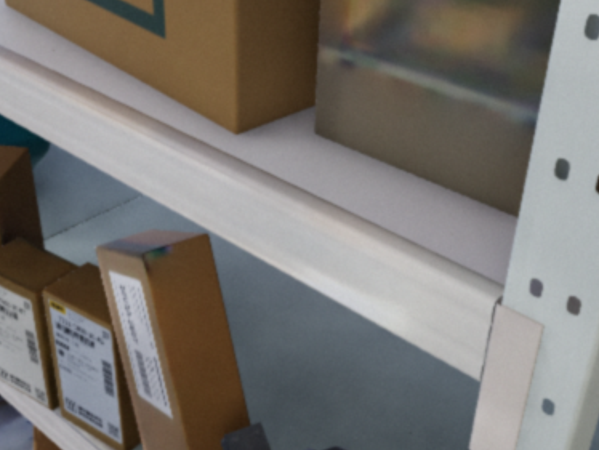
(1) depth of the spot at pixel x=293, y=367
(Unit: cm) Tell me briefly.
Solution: That's 94.8 centimetres.
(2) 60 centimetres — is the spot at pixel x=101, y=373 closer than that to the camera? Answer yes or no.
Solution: No
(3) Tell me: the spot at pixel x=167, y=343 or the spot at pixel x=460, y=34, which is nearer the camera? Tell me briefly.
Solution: The spot at pixel x=460, y=34 is closer.
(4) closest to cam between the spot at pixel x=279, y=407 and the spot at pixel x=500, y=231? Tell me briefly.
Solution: The spot at pixel x=500, y=231 sits closer.
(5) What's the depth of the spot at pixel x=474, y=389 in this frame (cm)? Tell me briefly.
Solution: Depth: 93.0 centimetres.
